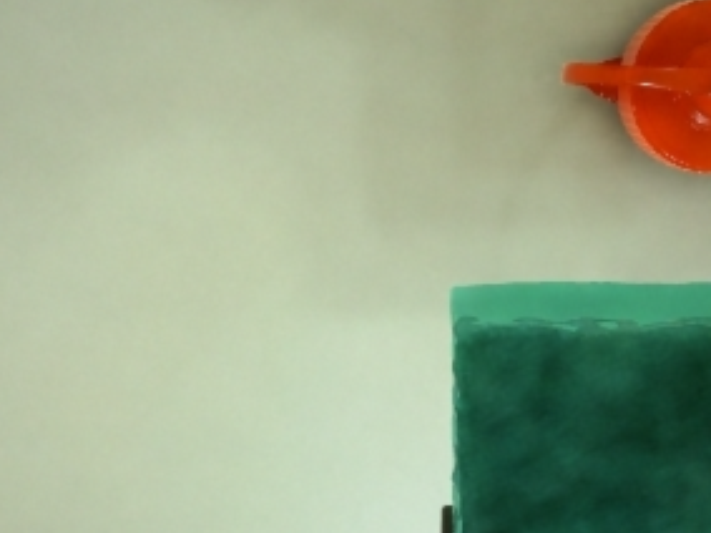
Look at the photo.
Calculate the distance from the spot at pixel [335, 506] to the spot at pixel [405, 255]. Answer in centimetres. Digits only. 7.2
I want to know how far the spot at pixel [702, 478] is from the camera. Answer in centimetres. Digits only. 14.1
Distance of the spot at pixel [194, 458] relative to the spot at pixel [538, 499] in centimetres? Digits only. 18.1
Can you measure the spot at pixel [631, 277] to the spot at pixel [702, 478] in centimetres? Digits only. 15.9
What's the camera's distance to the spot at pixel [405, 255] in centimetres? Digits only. 29.6
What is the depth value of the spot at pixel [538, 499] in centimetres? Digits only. 14.2
